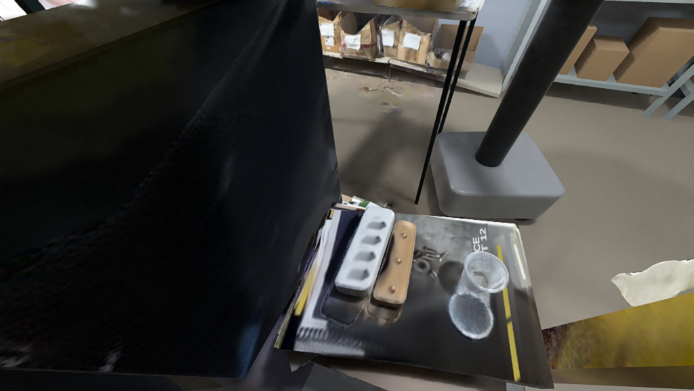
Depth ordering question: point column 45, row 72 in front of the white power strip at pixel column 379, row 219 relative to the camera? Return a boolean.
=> true
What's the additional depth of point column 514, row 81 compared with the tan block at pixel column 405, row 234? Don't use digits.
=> fifty-three centimetres
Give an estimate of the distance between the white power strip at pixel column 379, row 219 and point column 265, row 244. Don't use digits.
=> seventeen centimetres
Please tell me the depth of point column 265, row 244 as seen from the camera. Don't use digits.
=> thirty-one centimetres
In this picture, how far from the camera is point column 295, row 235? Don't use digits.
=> thirty-eight centimetres
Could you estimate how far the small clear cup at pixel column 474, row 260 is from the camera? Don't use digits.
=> thirty-three centimetres
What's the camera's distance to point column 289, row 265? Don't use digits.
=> thirty-nine centimetres
